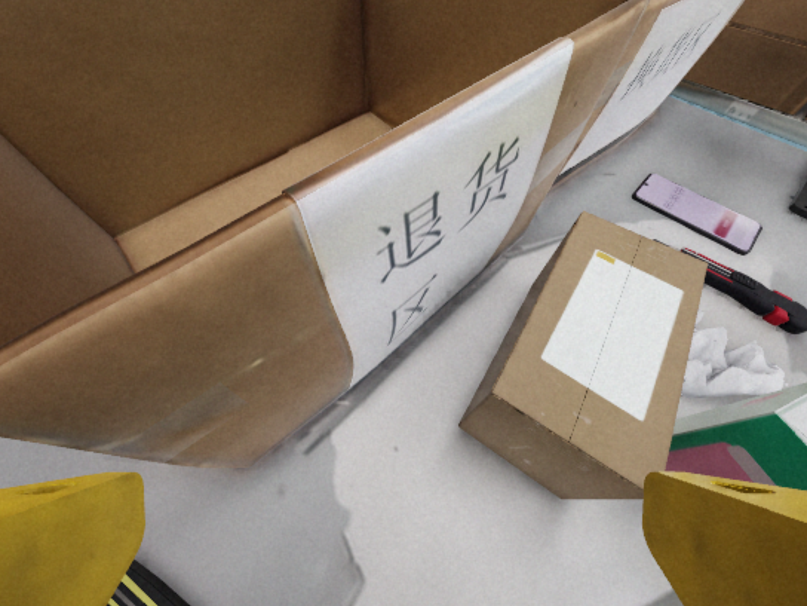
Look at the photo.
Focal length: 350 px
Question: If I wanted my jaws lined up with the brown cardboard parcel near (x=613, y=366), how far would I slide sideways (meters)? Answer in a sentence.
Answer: I need to move sideways to line up with the brown cardboard parcel near (x=613, y=366), and the move is 0.167 m right.

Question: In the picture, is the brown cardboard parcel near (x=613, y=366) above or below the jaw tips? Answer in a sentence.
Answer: The brown cardboard parcel near (x=613, y=366) appears above the jaw tips in the picture.

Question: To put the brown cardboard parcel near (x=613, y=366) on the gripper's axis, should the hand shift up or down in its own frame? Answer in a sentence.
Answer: For pointing at the brown cardboard parcel near (x=613, y=366), the required vertical shift in the gripper's frame is down.

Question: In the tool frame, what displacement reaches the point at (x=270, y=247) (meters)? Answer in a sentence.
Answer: The TCP reaches the point at (x=270, y=247) after a tool-frame translation of 0.051 m left, 0.047 m up and 0.088 m forward.

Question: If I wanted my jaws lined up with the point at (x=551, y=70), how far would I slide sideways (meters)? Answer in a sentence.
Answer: I need to move sideways to line up with the point at (x=551, y=70), and the move is 0.102 m right.

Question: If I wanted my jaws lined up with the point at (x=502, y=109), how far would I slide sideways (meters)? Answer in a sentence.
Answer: I need to move sideways to line up with the point at (x=502, y=109), and the move is 0.067 m right.

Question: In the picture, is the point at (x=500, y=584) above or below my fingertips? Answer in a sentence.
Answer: In the picture, the point at (x=500, y=584) is below the fingertips.

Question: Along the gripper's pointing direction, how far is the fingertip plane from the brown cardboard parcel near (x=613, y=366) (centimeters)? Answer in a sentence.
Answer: The fingertips would draw level with the brown cardboard parcel near (x=613, y=366) after a forward move of 18.9 cm.

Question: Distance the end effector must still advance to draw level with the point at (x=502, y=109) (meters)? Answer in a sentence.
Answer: Moving straight along its axis, the tool tip reaches the level of the point at (x=502, y=109) after 0.146 m.

